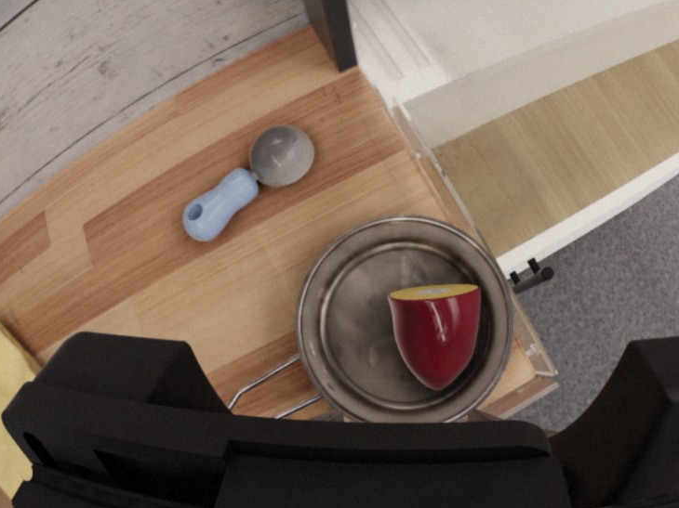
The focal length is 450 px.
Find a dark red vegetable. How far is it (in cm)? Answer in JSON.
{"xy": [436, 343], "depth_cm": 18.4}
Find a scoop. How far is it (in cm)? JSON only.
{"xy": [205, 217], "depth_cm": 21.7}
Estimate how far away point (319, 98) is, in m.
0.25
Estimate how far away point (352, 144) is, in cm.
24.5
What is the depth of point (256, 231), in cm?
23.6
